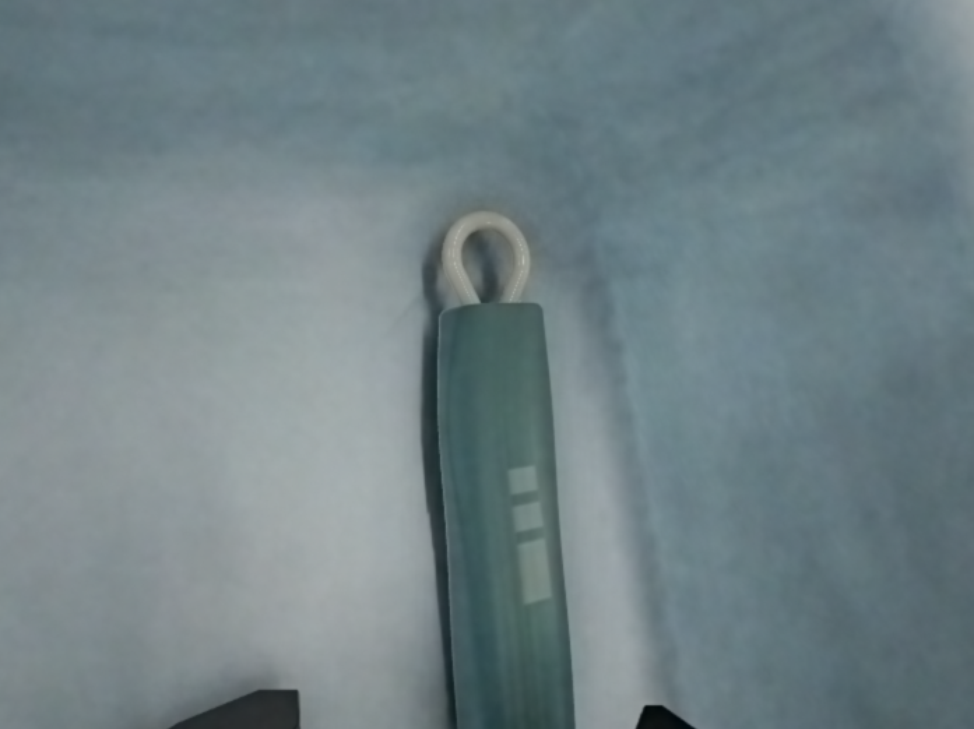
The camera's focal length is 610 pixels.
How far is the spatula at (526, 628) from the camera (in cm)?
7.8
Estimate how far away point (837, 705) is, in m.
0.07
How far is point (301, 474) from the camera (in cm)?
7.8
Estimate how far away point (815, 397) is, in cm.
6.8
